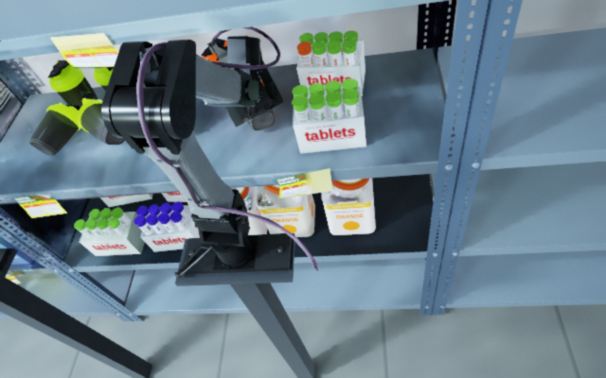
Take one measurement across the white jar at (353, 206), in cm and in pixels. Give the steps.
True size: about 13.0 cm
Edges: (324, 208), (373, 205)
Size in the image = sqrt((373 - 324)^2 + (208 - 205)^2) = 49 px
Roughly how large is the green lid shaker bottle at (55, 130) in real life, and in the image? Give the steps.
True size: about 11.1 cm
Edges: (42, 152), (65, 116)
Size in the image = sqrt((65 - 42)^2 + (152 - 116)^2) = 43 px
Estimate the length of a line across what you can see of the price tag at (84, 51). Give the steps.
True size: about 9.5 cm
Edges: (60, 53), (116, 49)
Size in the image = sqrt((116 - 60)^2 + (53 - 49)^2) = 56 px
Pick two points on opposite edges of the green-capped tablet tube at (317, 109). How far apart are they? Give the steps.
True size: about 5.5 cm
Edges: (316, 93), (319, 120)
Size in the image = sqrt((319 - 316)^2 + (120 - 93)^2) = 27 px
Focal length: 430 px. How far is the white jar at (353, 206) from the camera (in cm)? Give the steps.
Distance from the camera = focal length * true size / size in the image = 430 * 13.0 / 49 = 114.1 cm
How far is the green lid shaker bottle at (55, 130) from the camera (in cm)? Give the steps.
Distance from the camera = focal length * true size / size in the image = 430 * 11.1 / 43 = 111.0 cm
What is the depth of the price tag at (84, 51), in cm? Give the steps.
Distance from the camera = focal length * true size / size in the image = 430 * 9.5 / 56 = 72.9 cm
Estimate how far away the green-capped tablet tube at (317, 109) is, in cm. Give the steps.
Distance from the camera = focal length * true size / size in the image = 430 * 5.5 / 27 = 87.6 cm
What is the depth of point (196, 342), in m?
1.648
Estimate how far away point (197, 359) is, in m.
1.608
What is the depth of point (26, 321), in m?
1.105
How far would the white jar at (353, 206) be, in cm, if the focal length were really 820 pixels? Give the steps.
Distance from the camera = focal length * true size / size in the image = 820 * 13.0 / 49 = 217.6 cm
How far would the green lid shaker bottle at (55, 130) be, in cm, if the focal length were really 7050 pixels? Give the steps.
Distance from the camera = focal length * true size / size in the image = 7050 * 11.1 / 43 = 1819.9 cm
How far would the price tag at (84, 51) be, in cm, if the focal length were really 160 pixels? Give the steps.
Distance from the camera = focal length * true size / size in the image = 160 * 9.5 / 56 = 27.1 cm
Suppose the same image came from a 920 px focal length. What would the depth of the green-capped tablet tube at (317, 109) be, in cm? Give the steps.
Distance from the camera = focal length * true size / size in the image = 920 * 5.5 / 27 = 187.4 cm
